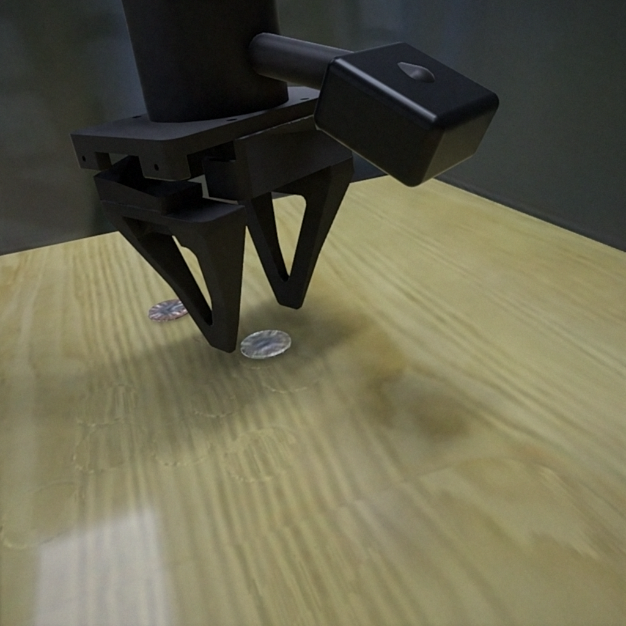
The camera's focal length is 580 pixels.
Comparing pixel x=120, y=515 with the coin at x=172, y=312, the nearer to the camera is pixel x=120, y=515.
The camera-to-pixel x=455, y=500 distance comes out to 18.6 centimetres.
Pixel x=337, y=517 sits 18.5 centimetres from the camera.
